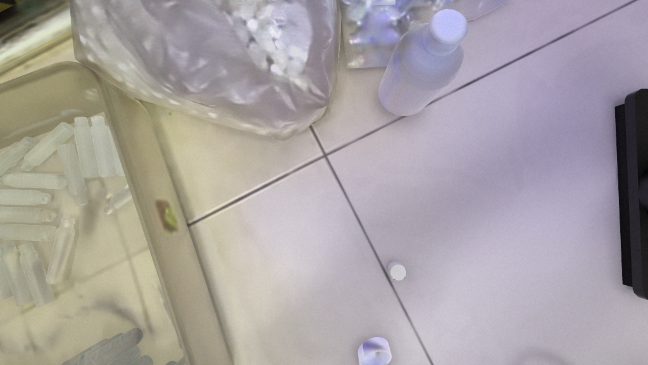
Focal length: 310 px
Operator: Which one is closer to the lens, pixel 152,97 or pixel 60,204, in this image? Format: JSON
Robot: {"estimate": "pixel 152,97"}
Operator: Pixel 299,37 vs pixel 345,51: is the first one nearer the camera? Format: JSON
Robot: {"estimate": true}
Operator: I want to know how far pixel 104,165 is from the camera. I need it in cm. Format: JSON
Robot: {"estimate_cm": 32.3}
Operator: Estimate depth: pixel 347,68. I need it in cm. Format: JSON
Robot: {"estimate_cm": 33.0}
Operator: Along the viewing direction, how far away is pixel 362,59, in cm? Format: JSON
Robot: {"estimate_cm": 32.7}
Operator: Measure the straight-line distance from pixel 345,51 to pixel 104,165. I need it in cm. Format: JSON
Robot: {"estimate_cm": 27.7}
